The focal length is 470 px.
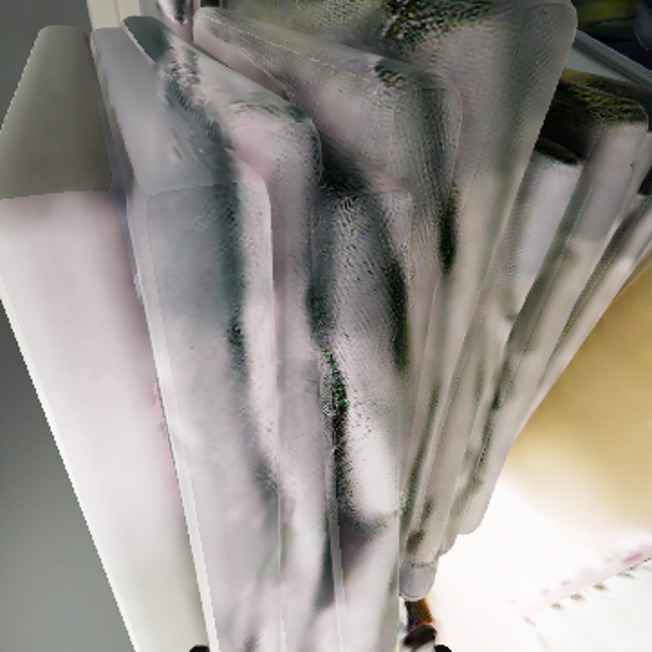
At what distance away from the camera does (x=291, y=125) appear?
0.479 ft

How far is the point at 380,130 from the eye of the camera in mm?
158

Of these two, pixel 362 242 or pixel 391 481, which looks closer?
pixel 362 242

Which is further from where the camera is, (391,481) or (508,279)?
(391,481)

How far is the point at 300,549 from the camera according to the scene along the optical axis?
24.8cm

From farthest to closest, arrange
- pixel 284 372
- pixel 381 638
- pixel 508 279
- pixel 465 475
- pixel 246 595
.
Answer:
pixel 465 475 > pixel 381 638 > pixel 246 595 > pixel 508 279 > pixel 284 372

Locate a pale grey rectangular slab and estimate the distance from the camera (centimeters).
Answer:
(85, 255), 12.8 centimeters

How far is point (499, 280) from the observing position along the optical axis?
0.213m

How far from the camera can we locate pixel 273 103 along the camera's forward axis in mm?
149

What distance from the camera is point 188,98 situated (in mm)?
173

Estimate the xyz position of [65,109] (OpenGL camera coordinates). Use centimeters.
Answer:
(-9.6, 8.2, -16.6)

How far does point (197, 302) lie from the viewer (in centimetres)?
14.1

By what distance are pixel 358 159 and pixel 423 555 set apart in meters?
0.269

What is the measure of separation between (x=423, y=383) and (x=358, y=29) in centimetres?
17.3

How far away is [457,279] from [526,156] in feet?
0.180

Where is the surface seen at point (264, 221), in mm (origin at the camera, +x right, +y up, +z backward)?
(-18, 34, -139)

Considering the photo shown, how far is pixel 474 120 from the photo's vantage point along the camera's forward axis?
0.162 meters

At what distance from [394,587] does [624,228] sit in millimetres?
249
